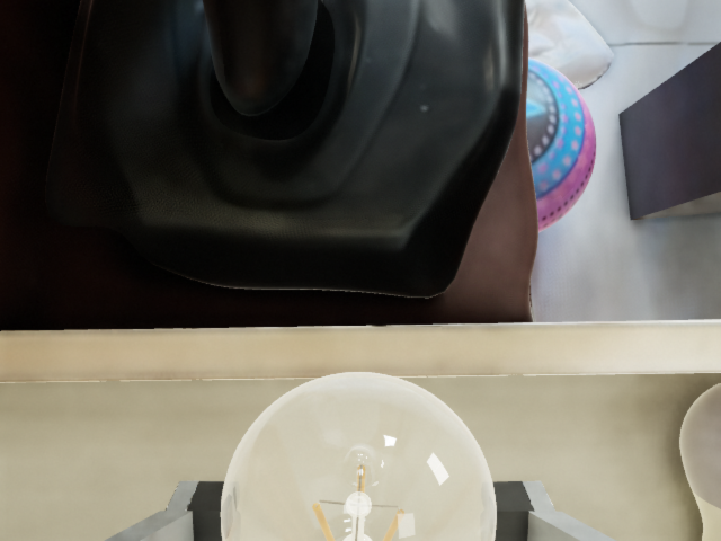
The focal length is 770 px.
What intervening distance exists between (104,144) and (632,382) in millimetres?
327

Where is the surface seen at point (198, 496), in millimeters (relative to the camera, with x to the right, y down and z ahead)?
(-39, 54, 183)

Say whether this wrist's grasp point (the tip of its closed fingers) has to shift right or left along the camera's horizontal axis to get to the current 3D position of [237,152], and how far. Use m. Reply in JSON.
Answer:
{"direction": "left", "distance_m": 0.068}

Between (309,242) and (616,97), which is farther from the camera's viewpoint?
(616,97)

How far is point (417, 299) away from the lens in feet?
1.603

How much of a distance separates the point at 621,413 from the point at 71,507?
23.7 cm

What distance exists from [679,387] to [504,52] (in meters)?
0.235

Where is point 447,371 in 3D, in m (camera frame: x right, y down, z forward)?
(0.026, 0.030, 0.230)

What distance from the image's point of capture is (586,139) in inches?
32.13

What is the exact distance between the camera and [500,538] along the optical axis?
0.179m

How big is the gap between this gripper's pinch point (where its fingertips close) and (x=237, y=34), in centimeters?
18.1

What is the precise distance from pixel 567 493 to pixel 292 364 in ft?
0.529

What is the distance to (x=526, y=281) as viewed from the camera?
0.507 metres

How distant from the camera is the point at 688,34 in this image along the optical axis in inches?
39.97

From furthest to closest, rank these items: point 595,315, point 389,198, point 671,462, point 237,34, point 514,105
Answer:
point 595,315 → point 514,105 → point 389,198 → point 671,462 → point 237,34

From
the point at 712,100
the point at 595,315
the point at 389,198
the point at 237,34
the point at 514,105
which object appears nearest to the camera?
the point at 237,34

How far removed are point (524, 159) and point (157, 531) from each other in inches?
15.76

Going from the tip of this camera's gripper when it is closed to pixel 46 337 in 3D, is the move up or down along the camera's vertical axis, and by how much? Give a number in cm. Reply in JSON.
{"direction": "up", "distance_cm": 4.0}

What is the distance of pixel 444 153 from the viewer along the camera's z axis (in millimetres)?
448

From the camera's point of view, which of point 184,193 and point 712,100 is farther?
point 712,100

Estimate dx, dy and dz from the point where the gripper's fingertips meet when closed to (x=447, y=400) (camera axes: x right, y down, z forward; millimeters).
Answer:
(38, -4, 133)

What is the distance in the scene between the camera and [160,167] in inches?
17.95

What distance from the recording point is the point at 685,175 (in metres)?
0.832

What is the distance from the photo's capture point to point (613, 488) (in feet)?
1.077

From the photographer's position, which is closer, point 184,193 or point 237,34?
point 237,34

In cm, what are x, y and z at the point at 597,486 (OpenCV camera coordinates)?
(10.1, 9.2, 32.8)
